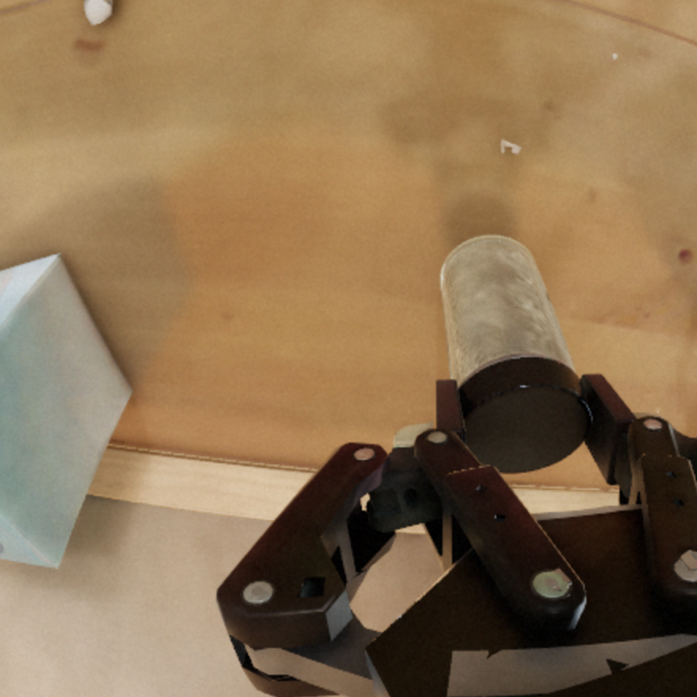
Estimate depth: the spice jar at (x=509, y=312). (Unit: cm) Leave out the unit. 16.4
Is it the case that the surface at (x=124, y=210) lies farther from the camera than the surface at (x=476, y=580)? Yes or no? yes
What is the true 3D distance from the spice jar at (x=509, y=312) to the light blue box at (x=37, y=381) (cm)? Leave out the unit. 23.6
Compute the depth of the light blue box at (x=37, y=381) in camera coordinates. (Unit: cm) Leave out the unit. 24.2
Of the two, the surface at (x=580, y=525) and the surface at (x=8, y=375), which one is farther back? surface at (x=8, y=375)
i need the depth for the surface at (x=587, y=441)
(Unit: cm) Leave out the unit. 15.1
What distance separates the surface at (x=421, y=103) from the camera (cm)? Leave out the unit. 19.9
